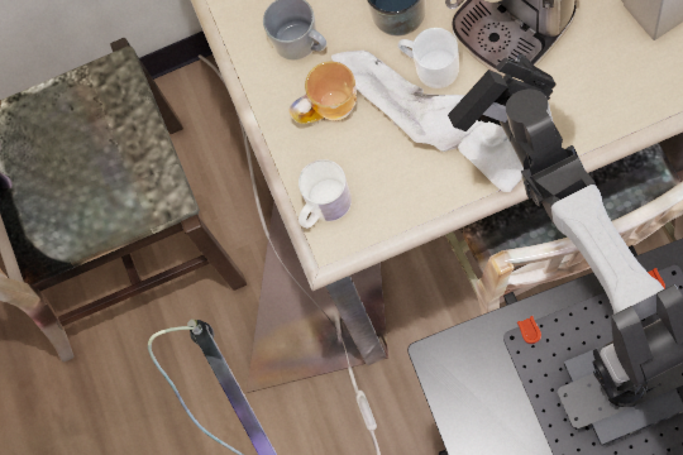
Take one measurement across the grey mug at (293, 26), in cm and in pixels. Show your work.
Physical size ≈ 8.4 cm
Edges: (269, 37), (314, 18)
Size in pixels = √((314 - 269)² + (37 - 18)²) = 49 px
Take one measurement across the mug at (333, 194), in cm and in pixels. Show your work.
Physical size ≈ 8.3 cm
Edges: (302, 194), (350, 194)
Size in pixels = 350 - 302 = 48 px
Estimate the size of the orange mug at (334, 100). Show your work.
Physical size ≈ 9.1 cm
Edges: (304, 84), (351, 110)
Size in pixels = √((351 - 304)² + (110 - 84)²) = 54 px
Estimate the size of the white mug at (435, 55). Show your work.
Physical size ≈ 10.6 cm
Edges: (420, 32), (453, 82)
Size in pixels = √((453 - 420)² + (82 - 32)²) = 60 px
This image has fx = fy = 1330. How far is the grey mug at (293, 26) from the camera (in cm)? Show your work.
Distance = focal length · physical size / size in pixels = 1330 · 8.4 / 49 = 228.0 cm
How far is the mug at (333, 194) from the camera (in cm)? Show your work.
Distance = focal length · physical size / size in pixels = 1330 · 8.3 / 48 = 230.0 cm
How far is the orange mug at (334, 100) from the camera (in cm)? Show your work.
Distance = focal length · physical size / size in pixels = 1330 · 9.1 / 54 = 224.1 cm
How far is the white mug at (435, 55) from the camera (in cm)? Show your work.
Distance = focal length · physical size / size in pixels = 1330 · 10.6 / 60 = 235.0 cm
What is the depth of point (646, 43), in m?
2.278
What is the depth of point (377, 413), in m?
2.921
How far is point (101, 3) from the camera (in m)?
2.887
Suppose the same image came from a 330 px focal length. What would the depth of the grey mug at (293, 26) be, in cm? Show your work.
Distance = focal length · physical size / size in pixels = 330 · 8.4 / 49 = 56.6 cm
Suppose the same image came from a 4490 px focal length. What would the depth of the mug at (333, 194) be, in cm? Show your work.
Distance = focal length · physical size / size in pixels = 4490 · 8.3 / 48 = 776.4 cm
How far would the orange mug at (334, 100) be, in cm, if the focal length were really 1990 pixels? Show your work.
Distance = focal length · physical size / size in pixels = 1990 · 9.1 / 54 = 335.4 cm
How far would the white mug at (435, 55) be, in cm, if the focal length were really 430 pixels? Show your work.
Distance = focal length · physical size / size in pixels = 430 · 10.6 / 60 = 76.0 cm
